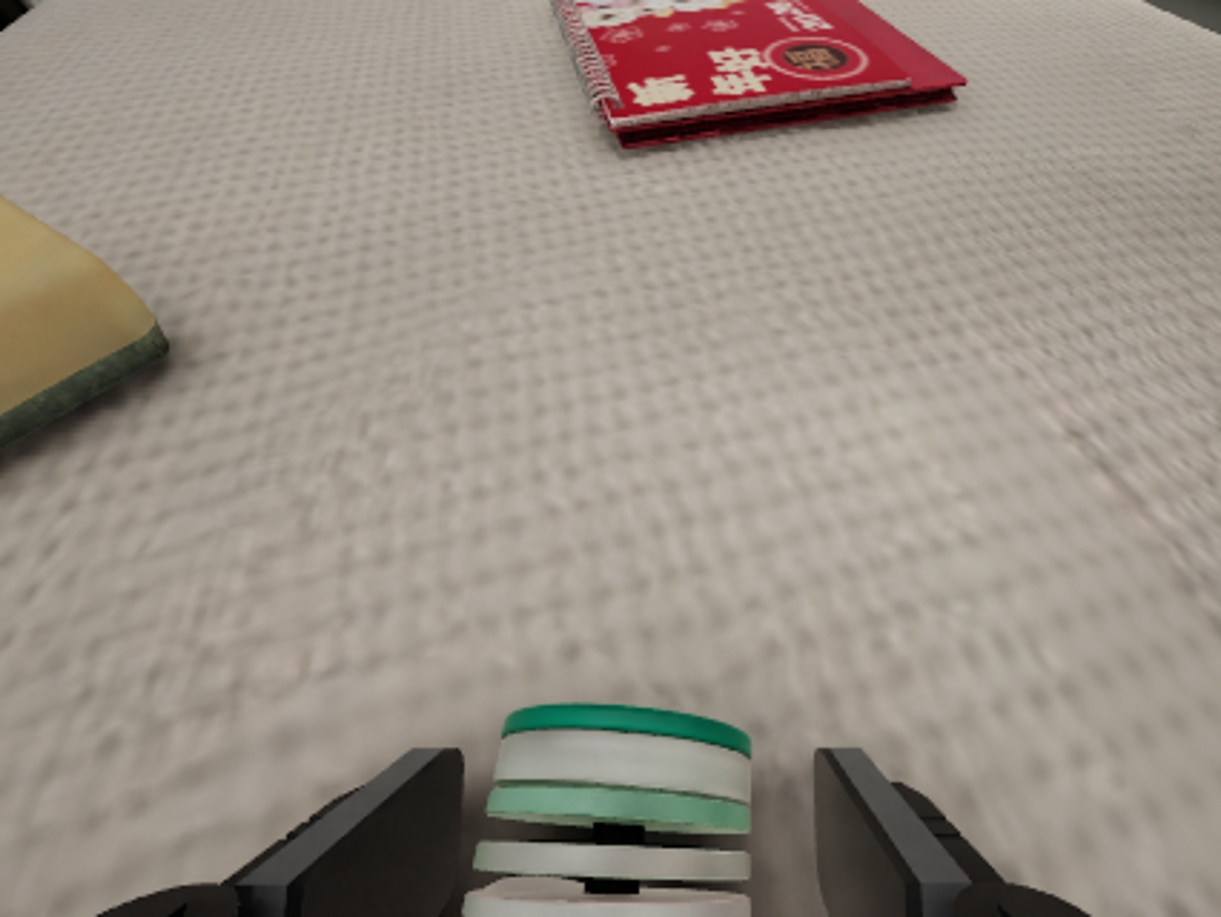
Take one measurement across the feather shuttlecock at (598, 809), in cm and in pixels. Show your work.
True span ~ 3.4 cm
Endpoints: (487, 809), (748, 809)
Span in pixels = 748 - 487 = 261 px
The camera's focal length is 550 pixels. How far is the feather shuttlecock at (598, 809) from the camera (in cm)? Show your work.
Distance = focal length * true span / span in pixels = 550 * 3.4 / 261 = 7.2 cm
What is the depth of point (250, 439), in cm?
14.6
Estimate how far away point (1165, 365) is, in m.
0.166
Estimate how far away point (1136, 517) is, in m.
0.135
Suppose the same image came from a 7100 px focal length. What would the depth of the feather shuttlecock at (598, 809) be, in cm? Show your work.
Distance = focal length * true span / span in pixels = 7100 * 3.4 / 261 = 92.5 cm
